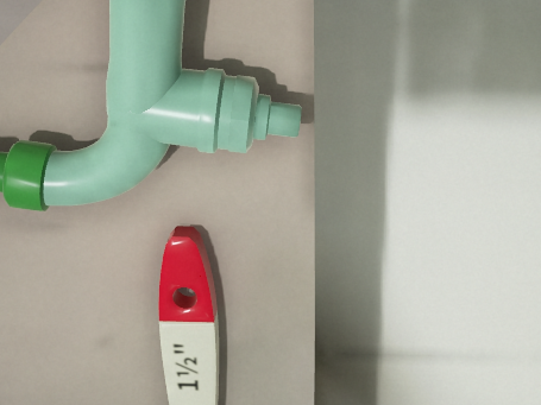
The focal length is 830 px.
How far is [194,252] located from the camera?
260mm

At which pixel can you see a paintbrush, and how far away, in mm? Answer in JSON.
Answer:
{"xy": [196, 367], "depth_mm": 279}

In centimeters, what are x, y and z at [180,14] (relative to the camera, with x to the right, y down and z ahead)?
(-2.4, -4.9, 21.9)

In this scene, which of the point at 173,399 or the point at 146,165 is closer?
the point at 146,165

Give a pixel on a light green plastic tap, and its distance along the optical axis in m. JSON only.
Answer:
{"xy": [140, 6], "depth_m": 0.211}

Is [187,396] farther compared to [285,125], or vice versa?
[187,396]

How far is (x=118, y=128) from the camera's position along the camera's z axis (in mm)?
233

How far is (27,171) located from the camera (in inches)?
9.53

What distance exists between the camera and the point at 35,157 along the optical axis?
0.799 ft

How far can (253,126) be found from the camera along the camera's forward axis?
230 mm

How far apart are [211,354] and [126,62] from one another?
105mm

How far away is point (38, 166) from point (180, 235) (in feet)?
0.154

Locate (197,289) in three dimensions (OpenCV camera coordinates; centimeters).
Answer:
(-2.3, 2.7, 26.6)

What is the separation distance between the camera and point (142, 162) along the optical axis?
0.238 m

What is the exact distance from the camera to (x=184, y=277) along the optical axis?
0.264m

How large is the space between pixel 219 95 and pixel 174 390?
110mm

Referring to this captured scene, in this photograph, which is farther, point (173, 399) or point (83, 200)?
point (173, 399)

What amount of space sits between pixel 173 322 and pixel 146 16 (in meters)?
0.105

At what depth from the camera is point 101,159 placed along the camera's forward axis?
24.0cm
